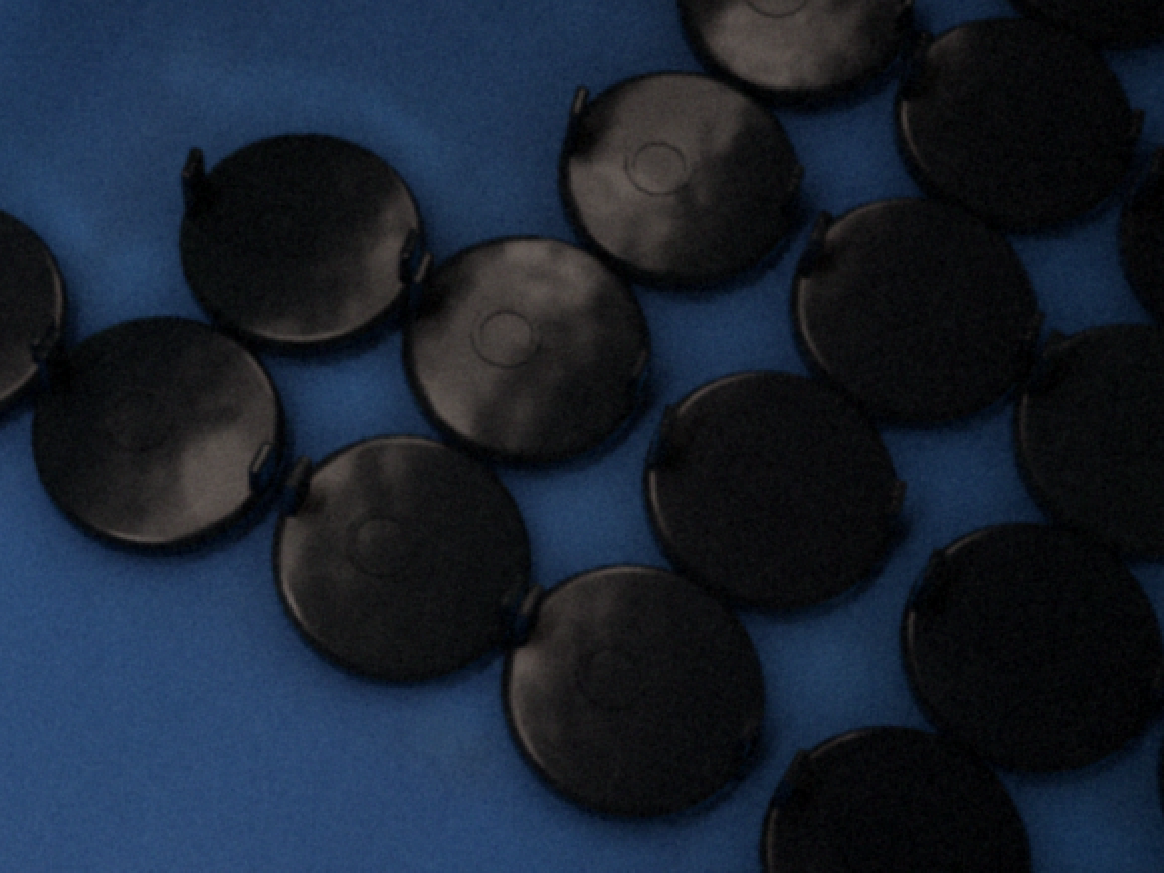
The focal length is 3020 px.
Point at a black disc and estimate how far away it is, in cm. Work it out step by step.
Location: (543, 381)
Edges: (402, 353), (650, 353)
Apparent size = 650 - 402 = 248 px
Actual size ≈ 2.2 cm
Distance = focal length · actual size / apparent size = 3020 · 2.2 / 248 = 26.8 cm
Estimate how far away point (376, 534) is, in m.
0.262
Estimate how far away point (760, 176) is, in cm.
27.9
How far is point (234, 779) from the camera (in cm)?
25.6
